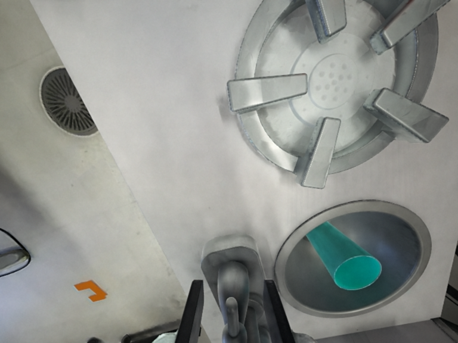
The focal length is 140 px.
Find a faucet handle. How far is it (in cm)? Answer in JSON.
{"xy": [235, 309], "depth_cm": 8.0}
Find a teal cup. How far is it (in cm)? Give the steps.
Location: (361, 270)
Endpoints: (329, 273), (353, 241)
Span in pixels = √((353 - 329)² + (273 - 241)²) = 40 px
Physical span ≈ 4.6 cm
Depth = focal length × physical span / span in pixels = 140 × 4.6 / 40 = 16.1 cm
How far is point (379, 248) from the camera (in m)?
0.178
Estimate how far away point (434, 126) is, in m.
0.085
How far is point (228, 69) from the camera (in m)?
0.099
